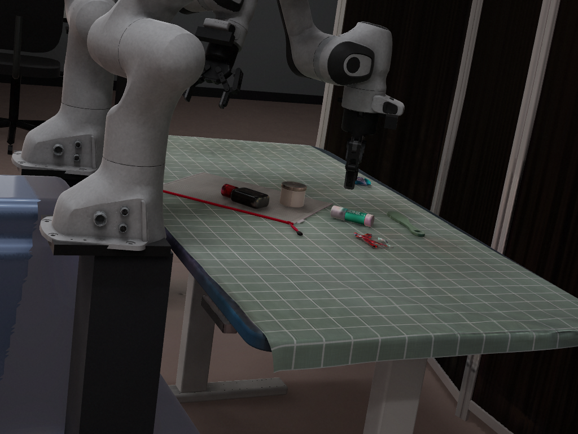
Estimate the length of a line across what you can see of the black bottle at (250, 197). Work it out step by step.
True size ≈ 8.4 cm
Edge pixels: (231, 192), (268, 203)
Size in pixels = √((268 − 231)² + (203 − 192)²) = 39 px
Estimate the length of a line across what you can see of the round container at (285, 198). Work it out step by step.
True size ≈ 5.4 cm
Edge pixels: (279, 196), (304, 199)
Size in pixels = √((304 − 279)² + (199 − 196)²) = 25 px
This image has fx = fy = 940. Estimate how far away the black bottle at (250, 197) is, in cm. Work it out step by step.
Depth = focal length × true size / size in pixels = 940 × 8.4 / 39 = 202.5 cm
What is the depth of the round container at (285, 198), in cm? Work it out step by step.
Depth = focal length × true size / size in pixels = 940 × 5.4 / 25 = 203.0 cm
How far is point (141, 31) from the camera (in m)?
1.564
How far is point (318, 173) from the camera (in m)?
2.461
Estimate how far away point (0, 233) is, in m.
1.749
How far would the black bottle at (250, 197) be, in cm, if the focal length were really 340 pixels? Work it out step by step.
Depth = focal length × true size / size in pixels = 340 × 8.4 / 39 = 73.2 cm
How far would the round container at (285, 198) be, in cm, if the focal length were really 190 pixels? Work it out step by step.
Depth = focal length × true size / size in pixels = 190 × 5.4 / 25 = 41.0 cm
